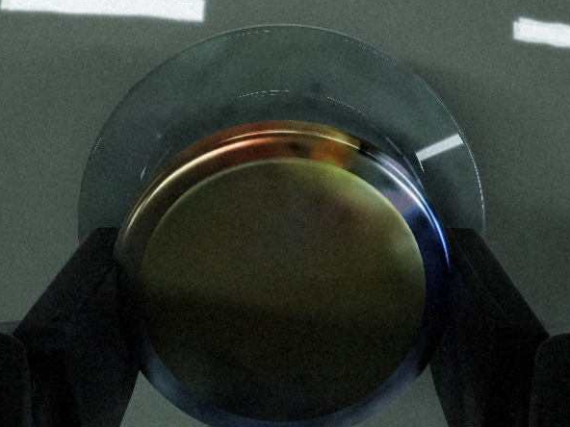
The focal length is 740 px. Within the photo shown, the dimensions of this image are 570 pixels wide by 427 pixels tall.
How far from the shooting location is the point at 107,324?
0.297ft

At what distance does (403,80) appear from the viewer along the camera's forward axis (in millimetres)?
111

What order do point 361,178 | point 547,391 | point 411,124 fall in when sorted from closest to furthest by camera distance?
point 547,391
point 361,178
point 411,124

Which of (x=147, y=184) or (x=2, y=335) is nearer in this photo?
(x=2, y=335)

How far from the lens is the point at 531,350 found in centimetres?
7.4

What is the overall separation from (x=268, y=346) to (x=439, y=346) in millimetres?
24

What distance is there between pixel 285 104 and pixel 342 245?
0.026 metres

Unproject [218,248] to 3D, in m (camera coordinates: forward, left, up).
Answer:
(0.093, 0.008, -0.004)

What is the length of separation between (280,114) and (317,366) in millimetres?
35

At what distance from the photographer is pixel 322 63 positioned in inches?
4.30

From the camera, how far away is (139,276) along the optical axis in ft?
0.309

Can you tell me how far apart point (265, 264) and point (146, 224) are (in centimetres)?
1.6

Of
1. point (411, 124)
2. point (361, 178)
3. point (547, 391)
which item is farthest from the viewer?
point (411, 124)

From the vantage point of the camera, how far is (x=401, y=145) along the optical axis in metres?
0.111

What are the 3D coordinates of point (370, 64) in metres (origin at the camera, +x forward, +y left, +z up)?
(0.110, -0.013, 0.022)

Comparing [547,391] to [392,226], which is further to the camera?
[392,226]

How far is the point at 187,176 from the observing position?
0.297 ft

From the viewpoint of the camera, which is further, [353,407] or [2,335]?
[353,407]

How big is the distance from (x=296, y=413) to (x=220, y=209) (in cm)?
3.0

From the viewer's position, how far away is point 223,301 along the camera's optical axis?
95mm

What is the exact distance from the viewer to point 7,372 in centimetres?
6.3

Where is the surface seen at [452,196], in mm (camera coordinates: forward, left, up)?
(115, -26, 3)
